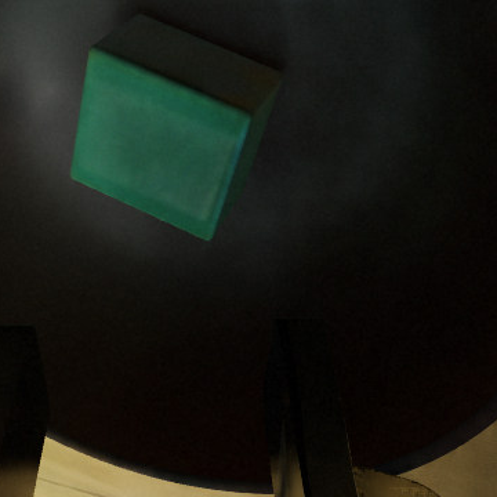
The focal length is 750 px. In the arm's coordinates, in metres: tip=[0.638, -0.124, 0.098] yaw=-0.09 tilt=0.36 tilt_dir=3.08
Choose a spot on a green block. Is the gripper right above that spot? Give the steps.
Green block: pixel (173, 118)
Going straight down, the gripper lands at: (292, 99)
Gap right in the picture ~ -0.021 m
Gap up in the picture ~ 0.006 m, ignoring height (the point only appears below the landing spot because of the viewpoint)
Picture right, in the arm's axes = (cos(yaw), sin(yaw)) = (cos(-0.09), sin(-0.09)) = (0.996, -0.090)
Picture up, in the arm's axes = (-sin(yaw), cos(yaw)) = (0.090, 0.996)
Move = gap right * picture right + gap up * picture up = -0.021 * (0.996, -0.090) + 0.006 * (0.090, 0.996) = (-0.020, 0.008) m
Target = tip + move = (0.638, -0.124) + (-0.020, 0.008) = (0.618, -0.116) m
Length of the move = sqrt((-0.020)**2 + 0.008**2) = 0.022 m
Lined up (within 0.02 m)? 0.022 >= 0.02, so no
